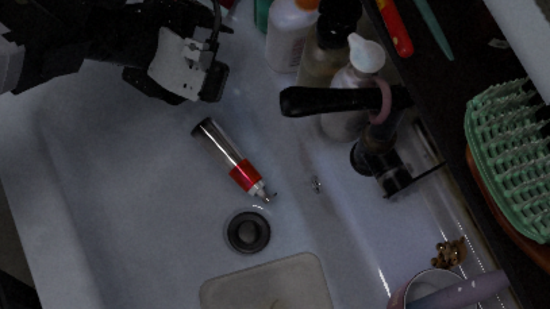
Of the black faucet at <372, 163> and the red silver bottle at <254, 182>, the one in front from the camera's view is the black faucet.
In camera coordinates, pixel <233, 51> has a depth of forty-one inches.
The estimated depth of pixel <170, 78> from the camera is twenty-seven inches.
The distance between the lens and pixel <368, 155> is thirty-three inches.
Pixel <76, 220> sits thirty-five inches from the camera.
